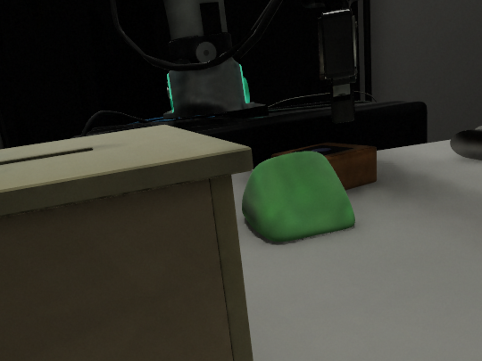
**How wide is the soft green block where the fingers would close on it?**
~9.1 centimeters.

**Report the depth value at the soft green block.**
~39.4 centimeters.

